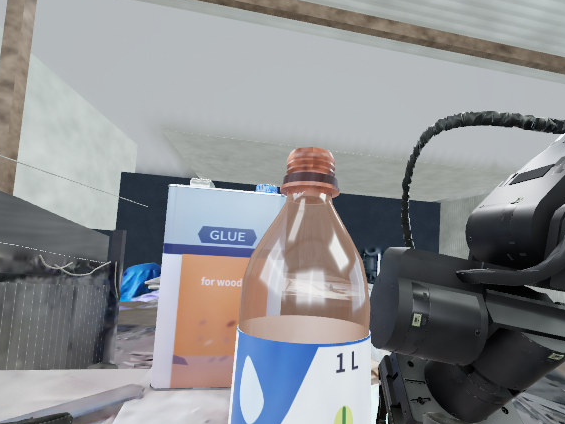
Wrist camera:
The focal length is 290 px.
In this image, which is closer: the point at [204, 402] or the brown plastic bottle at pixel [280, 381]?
brown plastic bottle at pixel [280, 381]
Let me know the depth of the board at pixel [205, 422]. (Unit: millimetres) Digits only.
350
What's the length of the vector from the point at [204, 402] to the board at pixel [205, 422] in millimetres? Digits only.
37
